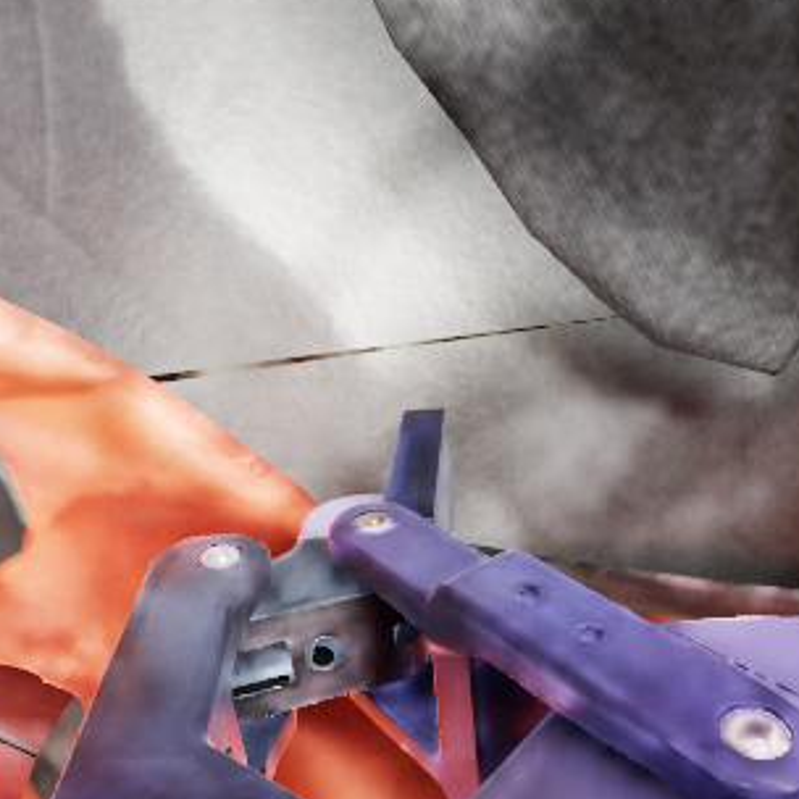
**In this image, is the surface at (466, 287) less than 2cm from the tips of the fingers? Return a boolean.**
false

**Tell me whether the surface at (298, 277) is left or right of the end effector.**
left

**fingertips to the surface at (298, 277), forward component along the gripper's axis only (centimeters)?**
1.5cm

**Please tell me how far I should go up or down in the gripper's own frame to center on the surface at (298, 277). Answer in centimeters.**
2.4cm up

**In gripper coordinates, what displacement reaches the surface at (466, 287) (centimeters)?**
4.0cm left, 2.2cm up, 1.4cm forward

